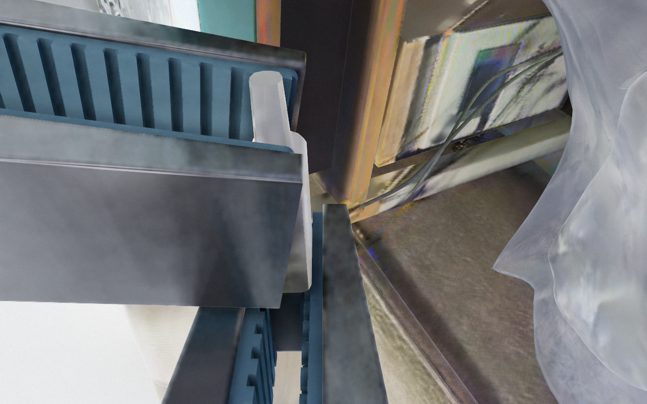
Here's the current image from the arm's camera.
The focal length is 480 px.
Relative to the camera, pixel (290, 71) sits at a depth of 0.07 m.
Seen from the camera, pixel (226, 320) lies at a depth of 0.07 m.
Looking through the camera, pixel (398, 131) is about 0.62 m away.
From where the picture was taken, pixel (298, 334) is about 0.08 m away.
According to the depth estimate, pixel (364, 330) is 0.07 m from the camera.
